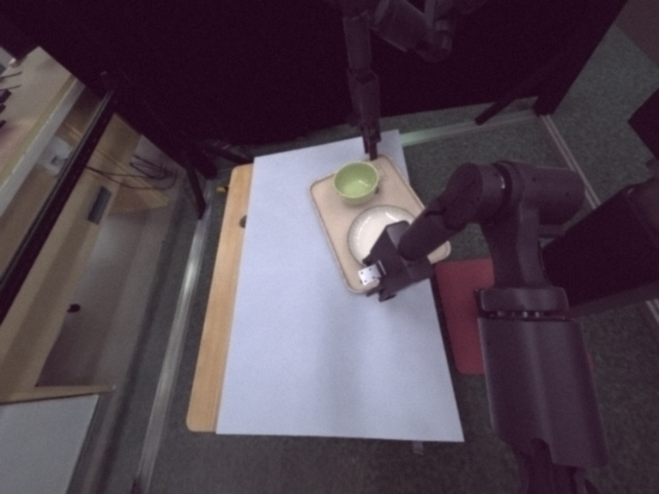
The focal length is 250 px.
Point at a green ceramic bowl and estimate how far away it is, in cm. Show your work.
Position in the image: (350, 183)
Endpoints: (341, 197), (372, 165)
Span in pixels = sqrt((372 - 341)**2 + (197 - 165)**2) = 45 px
Real span ~ 12.6 cm
Distance = focal length * real span / span in pixels = 250 * 12.6 / 45 = 70.0 cm
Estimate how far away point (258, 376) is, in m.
0.572
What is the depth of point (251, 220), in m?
0.768
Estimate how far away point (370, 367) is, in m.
0.531
